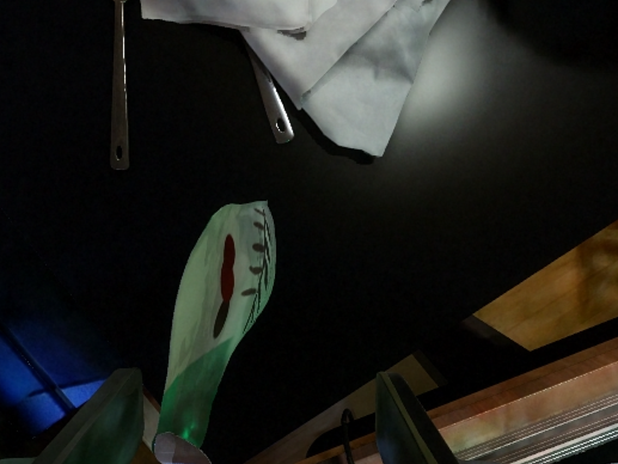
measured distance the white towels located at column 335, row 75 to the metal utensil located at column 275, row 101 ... 6.1cm.
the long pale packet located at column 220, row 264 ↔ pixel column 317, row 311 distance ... 19.6cm.
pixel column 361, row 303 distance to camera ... 36.3cm.
